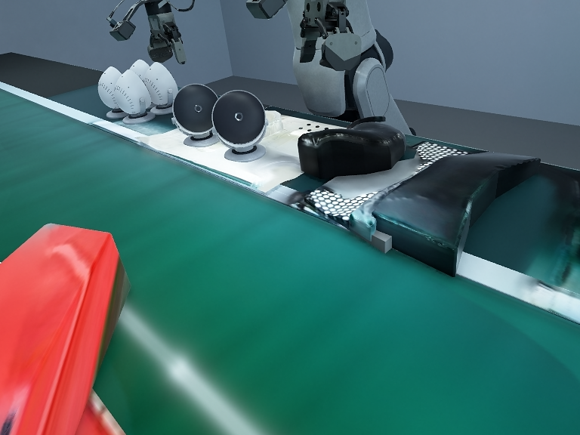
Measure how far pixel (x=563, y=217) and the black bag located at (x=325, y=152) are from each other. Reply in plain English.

The distance separating pixel (x=563, y=217) and the black bag located at (x=325, y=152) is roughly 39.3 centimetres.

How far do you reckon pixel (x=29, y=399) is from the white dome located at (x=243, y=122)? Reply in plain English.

Pixel (x=29, y=399) and the white dome located at (x=243, y=122) are 66.2 centimetres apart.

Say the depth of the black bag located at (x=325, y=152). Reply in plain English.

The distance from the camera to the black bag located at (x=325, y=152) is 79.2 centimetres.

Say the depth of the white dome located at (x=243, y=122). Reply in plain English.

The white dome located at (x=243, y=122) lies at roughly 90.6 centimetres from the camera.

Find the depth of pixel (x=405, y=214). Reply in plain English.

The camera is separated from pixel (x=405, y=214) by 60.5 centimetres.

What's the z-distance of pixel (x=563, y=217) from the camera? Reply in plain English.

The camera sees pixel (x=563, y=217) at a depth of 64.0 centimetres.

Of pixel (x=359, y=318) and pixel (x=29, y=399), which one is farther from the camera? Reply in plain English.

Out of pixel (x=29, y=399) and pixel (x=359, y=318), the one further from the camera is pixel (x=359, y=318).

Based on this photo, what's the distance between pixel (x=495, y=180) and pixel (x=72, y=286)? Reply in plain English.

From pixel (x=495, y=180) to pixel (x=72, y=286) it is 61.3 centimetres.

